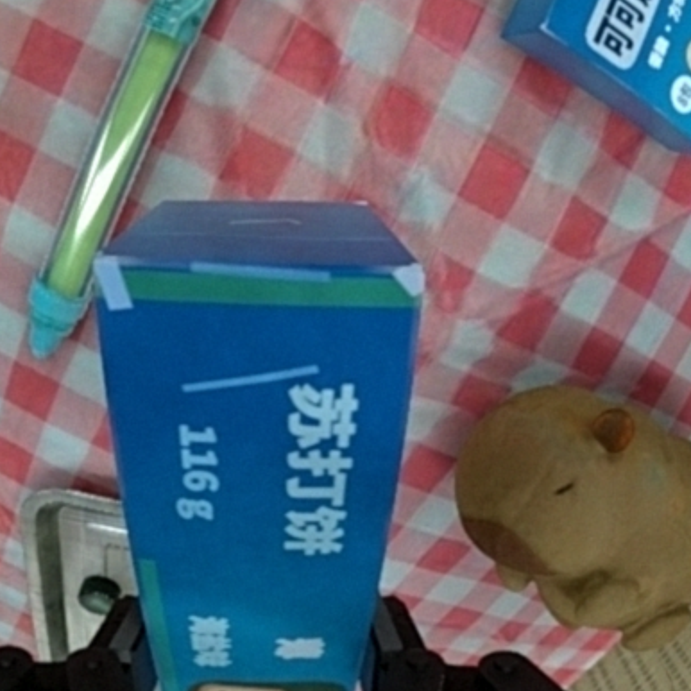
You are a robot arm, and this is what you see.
From the viewpoint of this photo, the brown capybara plush at (616, 528) is 261 mm away.
In camera coordinates, the toy water gun at (127, 138) has a depth of 228 mm.
The camera sees the blue cookie box at (228, 310) at a depth of 89 mm.
Point (528, 561) has a depth from the camera of 273 mm.
Relative to the camera, point (319, 86) sits at a depth of 257 mm.
Point (206, 400) has a depth from the camera of 96 mm.
Looking through the camera, point (67, 457) is about 328 mm away.
